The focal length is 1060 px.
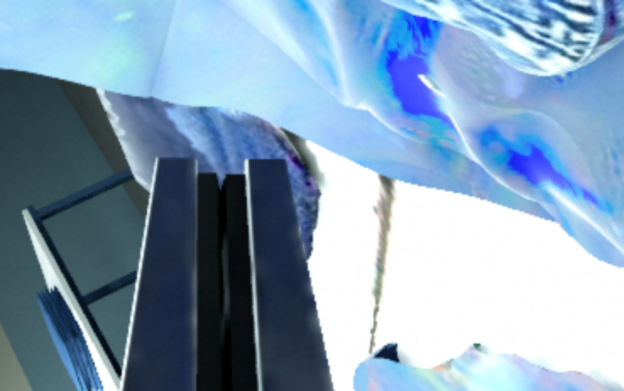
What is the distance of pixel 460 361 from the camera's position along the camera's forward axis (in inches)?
35.27

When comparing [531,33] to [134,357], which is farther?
[531,33]

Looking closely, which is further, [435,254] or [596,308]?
[435,254]

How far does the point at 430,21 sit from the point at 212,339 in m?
0.39

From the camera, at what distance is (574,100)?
0.43m

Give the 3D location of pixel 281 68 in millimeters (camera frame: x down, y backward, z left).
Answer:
(-80, -666, 19)

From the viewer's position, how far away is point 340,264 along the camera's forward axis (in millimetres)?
1129

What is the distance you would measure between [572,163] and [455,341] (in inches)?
18.78

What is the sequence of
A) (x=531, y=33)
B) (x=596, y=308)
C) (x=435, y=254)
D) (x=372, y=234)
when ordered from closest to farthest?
(x=531, y=33) < (x=596, y=308) < (x=435, y=254) < (x=372, y=234)

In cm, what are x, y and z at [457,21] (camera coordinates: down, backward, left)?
(-6.8, -41.6, -5.6)

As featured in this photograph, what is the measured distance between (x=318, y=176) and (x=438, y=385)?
9.82 inches

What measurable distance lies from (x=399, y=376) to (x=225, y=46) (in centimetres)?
43.0

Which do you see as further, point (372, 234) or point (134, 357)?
point (372, 234)

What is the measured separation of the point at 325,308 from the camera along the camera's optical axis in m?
1.24

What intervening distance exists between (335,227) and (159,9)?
0.47 meters

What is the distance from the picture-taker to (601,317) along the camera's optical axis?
721 mm

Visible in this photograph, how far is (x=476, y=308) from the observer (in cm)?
88.4

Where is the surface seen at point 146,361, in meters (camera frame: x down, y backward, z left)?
(0.013, -0.082, 0.013)

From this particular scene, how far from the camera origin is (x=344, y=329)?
3.986 feet

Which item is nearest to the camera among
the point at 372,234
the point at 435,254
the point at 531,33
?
the point at 531,33

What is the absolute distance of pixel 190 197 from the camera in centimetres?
9.8

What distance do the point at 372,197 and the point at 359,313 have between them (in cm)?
21.4

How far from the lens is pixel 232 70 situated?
706 mm
